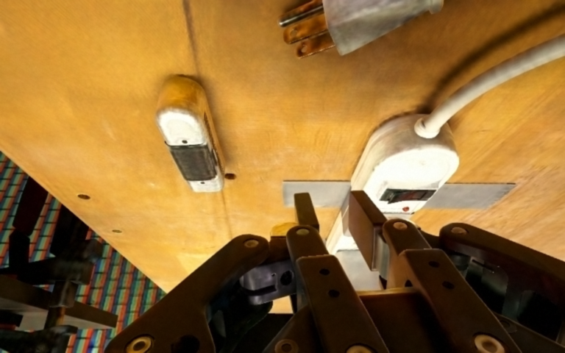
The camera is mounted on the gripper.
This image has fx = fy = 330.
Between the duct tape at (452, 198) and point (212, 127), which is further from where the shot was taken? duct tape at (452, 198)
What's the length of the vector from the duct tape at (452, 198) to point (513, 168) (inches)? 2.1
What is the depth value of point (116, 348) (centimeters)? 7.2
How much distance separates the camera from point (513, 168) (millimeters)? 247
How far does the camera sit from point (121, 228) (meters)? 0.343
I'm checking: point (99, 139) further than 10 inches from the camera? No
